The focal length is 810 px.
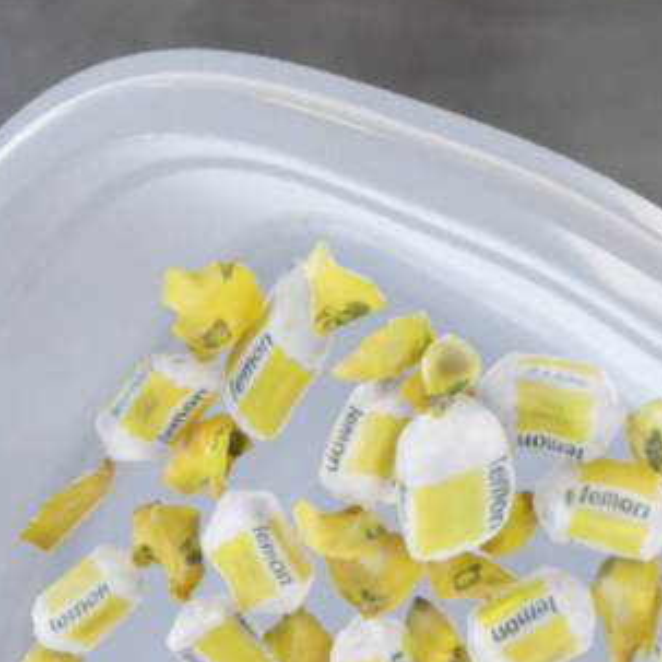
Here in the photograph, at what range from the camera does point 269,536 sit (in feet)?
0.512

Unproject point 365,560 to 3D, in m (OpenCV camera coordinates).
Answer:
(0.007, 0.043, 0.158)

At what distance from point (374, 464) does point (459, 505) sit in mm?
18

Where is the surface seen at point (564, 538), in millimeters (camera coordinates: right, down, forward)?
(43, 38, 148)

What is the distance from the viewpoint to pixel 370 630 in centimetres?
15.7

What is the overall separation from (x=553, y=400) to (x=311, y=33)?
9.0 cm

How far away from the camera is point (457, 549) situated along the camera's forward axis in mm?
146

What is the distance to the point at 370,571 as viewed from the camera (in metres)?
0.158

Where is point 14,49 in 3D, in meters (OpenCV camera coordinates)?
(-0.069, -0.062, 0.181)

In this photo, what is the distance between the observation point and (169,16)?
174 mm

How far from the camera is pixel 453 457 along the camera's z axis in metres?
0.140

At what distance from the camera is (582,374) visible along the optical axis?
0.146m

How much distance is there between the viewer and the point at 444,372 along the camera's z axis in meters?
0.145

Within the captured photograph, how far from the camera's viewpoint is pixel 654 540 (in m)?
0.140

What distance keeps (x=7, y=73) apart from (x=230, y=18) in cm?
5.1

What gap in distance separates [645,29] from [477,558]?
108 mm
